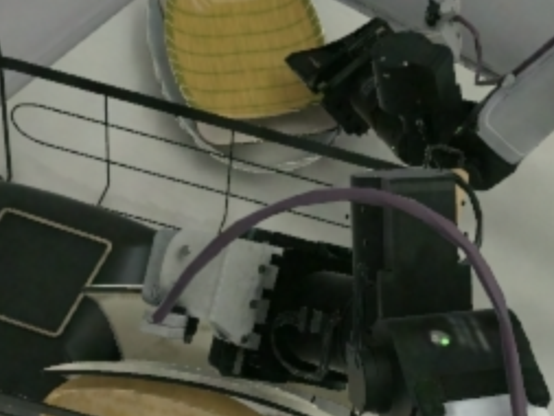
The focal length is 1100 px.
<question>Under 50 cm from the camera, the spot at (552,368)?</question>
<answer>nope</answer>
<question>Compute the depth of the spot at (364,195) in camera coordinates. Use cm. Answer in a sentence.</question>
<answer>The range from the camera to the spot at (364,195) is 53.1 cm.</answer>
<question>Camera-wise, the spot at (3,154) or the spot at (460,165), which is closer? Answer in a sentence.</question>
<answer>Comparing how far the spot at (3,154) and the spot at (460,165) are from the camera, the nearer is the spot at (460,165).</answer>
